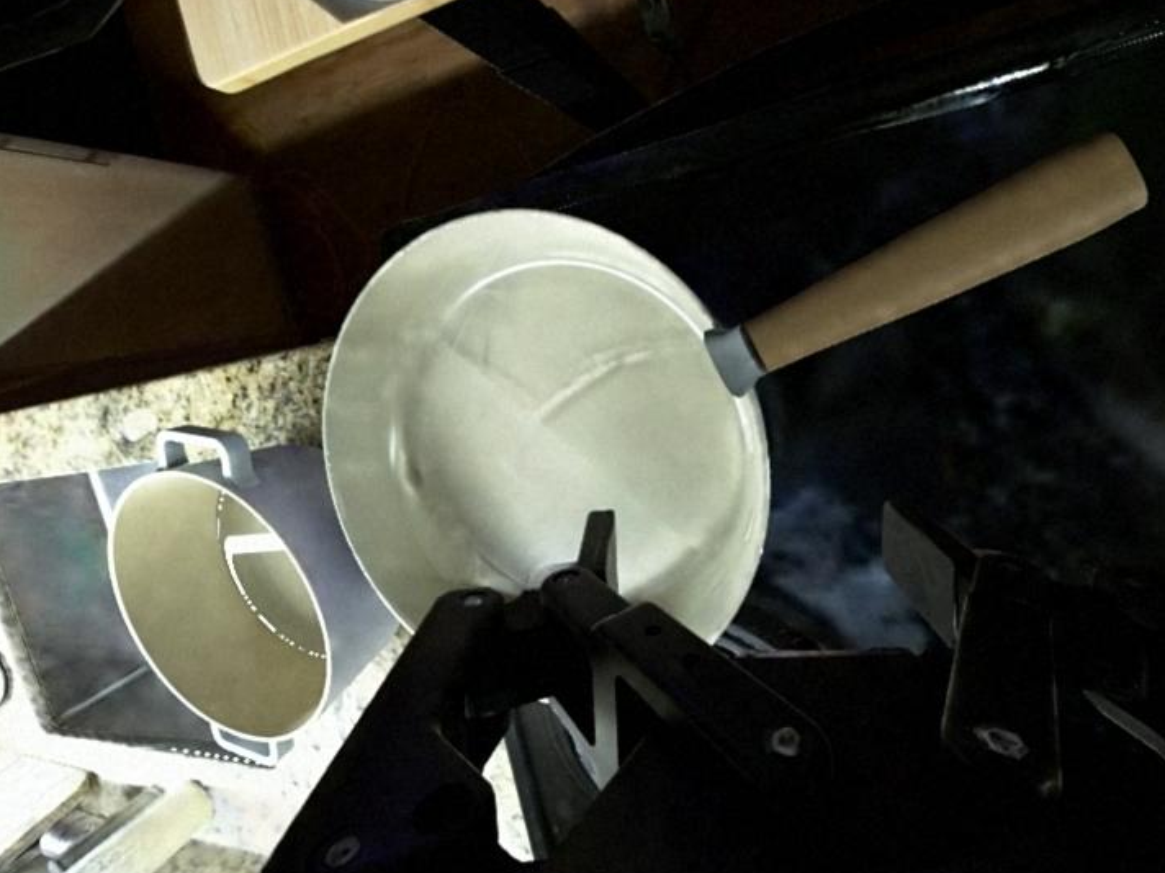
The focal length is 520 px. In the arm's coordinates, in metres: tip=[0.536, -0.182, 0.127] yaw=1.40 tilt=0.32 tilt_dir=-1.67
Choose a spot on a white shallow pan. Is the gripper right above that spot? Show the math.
White shallow pan: pixel (445, 357)
Where the gripper would land: (778, 408)
Offset right in the picture ≈ -0.226 m
Offset up in the picture ≈ 0.031 m
Picture right, in the arm's axes = (cos(yaw), sin(yaw)) = (cos(1.40), sin(1.40)) = (0.170, 0.985)
Picture up, in the arm's axes = (-sin(yaw), cos(yaw)) = (-0.985, 0.170)
Move = offset right × picture right + offset up × picture up = -0.226 × (0.170, 0.985) + 0.031 × (-0.985, 0.170) = (-0.069, -0.217) m
Target = tip + move = (0.536, -0.182) + (-0.069, -0.217) = (0.467, -0.399) m
Distance to move = √((-0.069)² + (-0.217)²) = 0.228 m
Lined up (within 0.02 m)? 0.228 ≥ 0.02, so no
